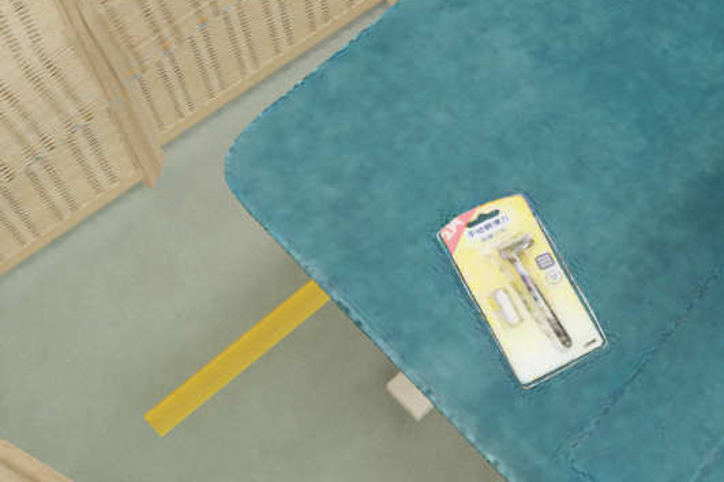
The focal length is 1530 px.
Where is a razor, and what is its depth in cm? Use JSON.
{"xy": [503, 236], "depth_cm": 158.8}
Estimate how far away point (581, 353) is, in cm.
154.2
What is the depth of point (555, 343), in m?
1.546
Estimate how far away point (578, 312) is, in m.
1.557
